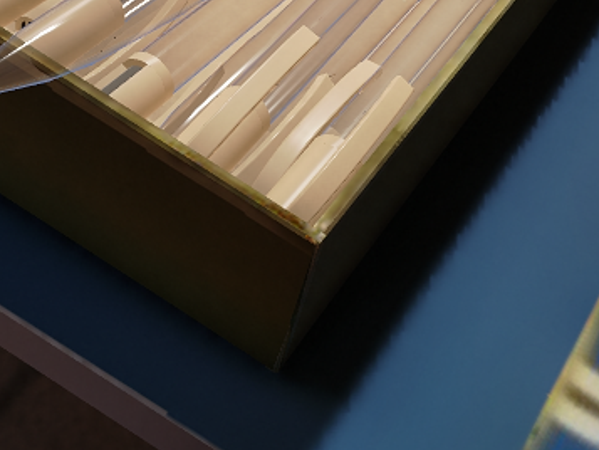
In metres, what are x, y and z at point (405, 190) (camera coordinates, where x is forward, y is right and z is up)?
(0.187, 0.019, 0.006)

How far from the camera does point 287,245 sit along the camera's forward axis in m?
0.14

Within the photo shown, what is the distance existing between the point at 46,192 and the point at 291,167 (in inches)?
1.58

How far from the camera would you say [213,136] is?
0.16 metres

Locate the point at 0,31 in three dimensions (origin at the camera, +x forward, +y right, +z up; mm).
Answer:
(153, -44, 28)

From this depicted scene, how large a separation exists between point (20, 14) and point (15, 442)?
0.19 meters

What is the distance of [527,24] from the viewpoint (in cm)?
21.7

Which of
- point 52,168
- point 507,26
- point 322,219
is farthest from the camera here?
point 507,26

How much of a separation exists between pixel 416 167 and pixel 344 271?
0.98 inches

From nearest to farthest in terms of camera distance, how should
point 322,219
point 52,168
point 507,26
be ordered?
point 322,219
point 52,168
point 507,26

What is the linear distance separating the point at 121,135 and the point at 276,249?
0.03m

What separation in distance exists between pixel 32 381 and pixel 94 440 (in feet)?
0.10

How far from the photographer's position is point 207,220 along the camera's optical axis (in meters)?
0.15

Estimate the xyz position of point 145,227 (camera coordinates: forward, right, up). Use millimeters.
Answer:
(161, -24, 0)

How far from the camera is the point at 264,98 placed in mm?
170

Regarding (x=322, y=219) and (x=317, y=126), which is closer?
(x=322, y=219)

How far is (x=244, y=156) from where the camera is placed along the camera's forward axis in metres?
0.18

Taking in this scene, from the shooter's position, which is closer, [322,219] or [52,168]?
[322,219]

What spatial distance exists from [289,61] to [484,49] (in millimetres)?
35

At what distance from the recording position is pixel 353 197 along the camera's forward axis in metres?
0.15

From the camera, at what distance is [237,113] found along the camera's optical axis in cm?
16.4

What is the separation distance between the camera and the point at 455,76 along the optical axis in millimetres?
169
